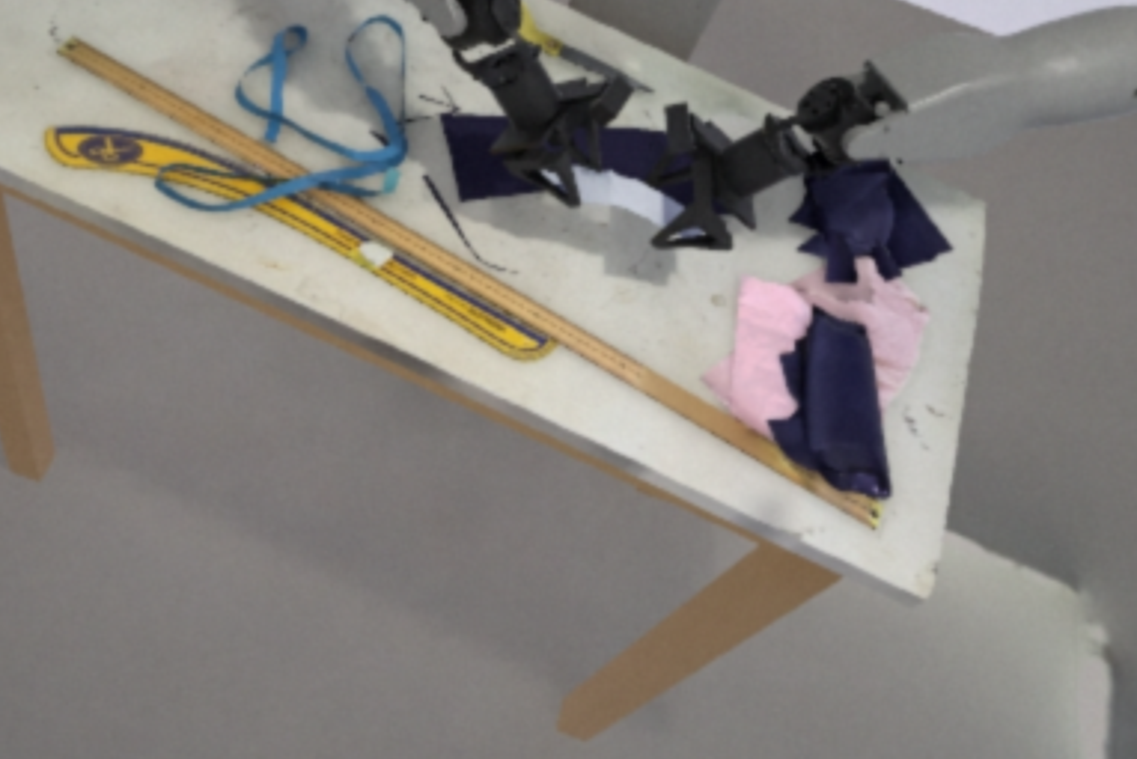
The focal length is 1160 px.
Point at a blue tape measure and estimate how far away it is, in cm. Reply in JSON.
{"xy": [391, 159], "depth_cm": 131.0}
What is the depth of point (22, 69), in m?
1.270
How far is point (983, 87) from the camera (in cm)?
104.9
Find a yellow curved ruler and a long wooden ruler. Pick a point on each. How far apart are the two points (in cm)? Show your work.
Yellow curved ruler: pixel (501, 328), depth ≈ 122.0 cm
Long wooden ruler: pixel (692, 406), depth ≈ 121.7 cm
Offset in the image plane ≈ 21.5 cm
Depth offset = 122.0 − 121.7 = 0.3 cm
Distance = √(offset in the image plane² + depth offset²) = √(21.5² + 0.3²) = 21.5 cm
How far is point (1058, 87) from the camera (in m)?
1.070
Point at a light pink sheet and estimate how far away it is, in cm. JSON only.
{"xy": [760, 352], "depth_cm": 127.5}
